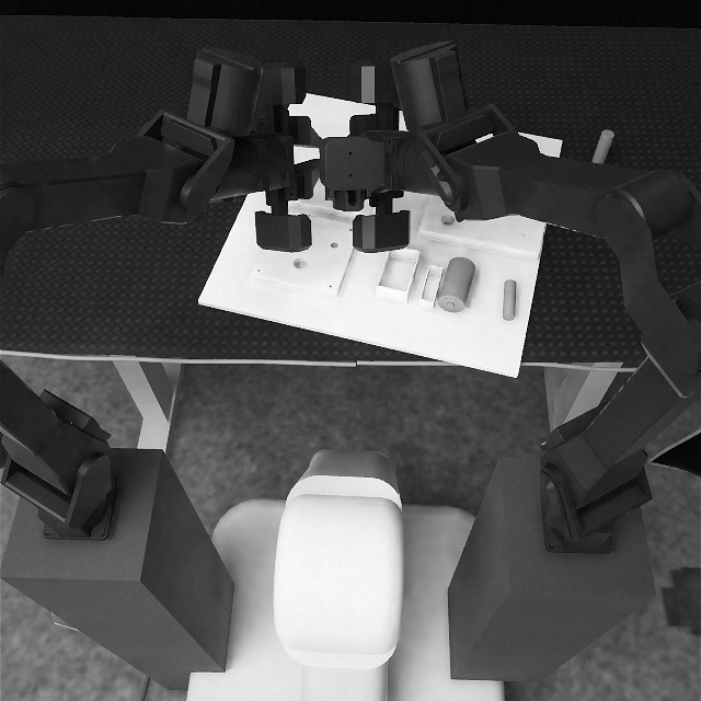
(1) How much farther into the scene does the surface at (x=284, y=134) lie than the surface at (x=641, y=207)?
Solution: Approximately 31.6 centimeters.
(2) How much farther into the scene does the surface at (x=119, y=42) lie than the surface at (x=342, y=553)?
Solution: Approximately 43.7 centimeters.
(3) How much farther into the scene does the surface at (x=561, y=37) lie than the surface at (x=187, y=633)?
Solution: Approximately 20.8 centimeters.
